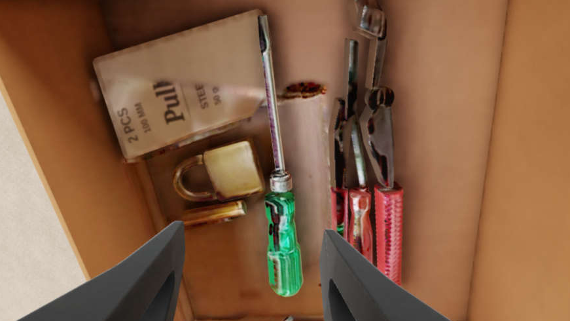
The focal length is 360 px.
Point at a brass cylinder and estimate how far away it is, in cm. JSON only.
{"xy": [233, 208], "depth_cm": 23.6}
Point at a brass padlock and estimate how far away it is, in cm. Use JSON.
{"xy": [235, 162], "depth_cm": 21.8}
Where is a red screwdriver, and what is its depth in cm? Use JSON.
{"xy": [358, 212], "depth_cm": 22.4}
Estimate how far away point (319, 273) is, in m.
0.27
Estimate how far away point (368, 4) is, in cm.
17.3
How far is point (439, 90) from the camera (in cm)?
20.1
